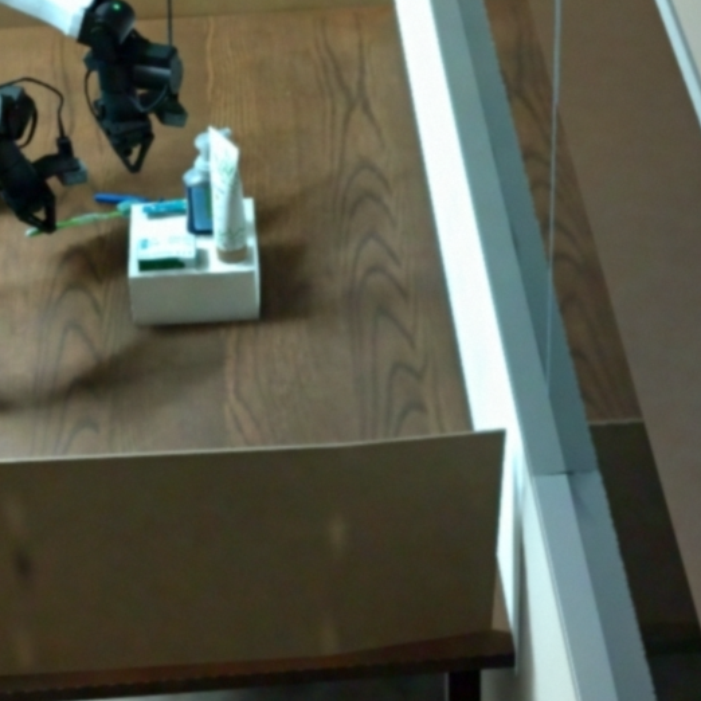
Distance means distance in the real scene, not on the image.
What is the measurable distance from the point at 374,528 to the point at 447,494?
0.099 metres

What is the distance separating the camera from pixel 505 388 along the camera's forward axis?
9.400 feet

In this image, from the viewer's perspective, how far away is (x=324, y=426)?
10.893 feet

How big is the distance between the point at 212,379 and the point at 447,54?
58.5 cm

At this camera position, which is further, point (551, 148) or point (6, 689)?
point (6, 689)

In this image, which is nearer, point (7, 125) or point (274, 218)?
point (7, 125)

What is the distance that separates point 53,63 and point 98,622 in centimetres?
149.7

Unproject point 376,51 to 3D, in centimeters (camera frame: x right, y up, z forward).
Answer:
(4.6, 53.0, 412.0)

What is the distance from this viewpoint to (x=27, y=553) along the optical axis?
2.826 metres

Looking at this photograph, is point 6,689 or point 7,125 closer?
point 6,689

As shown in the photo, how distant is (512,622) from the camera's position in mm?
2976

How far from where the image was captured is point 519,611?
9.558 feet

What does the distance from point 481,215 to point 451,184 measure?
0.354 m

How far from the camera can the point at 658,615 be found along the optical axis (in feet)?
6.799

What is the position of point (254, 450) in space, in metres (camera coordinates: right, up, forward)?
(-0.113, -0.118, 2.749)

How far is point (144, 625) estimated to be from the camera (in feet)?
9.559

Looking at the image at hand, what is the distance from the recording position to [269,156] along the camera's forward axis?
12.690ft
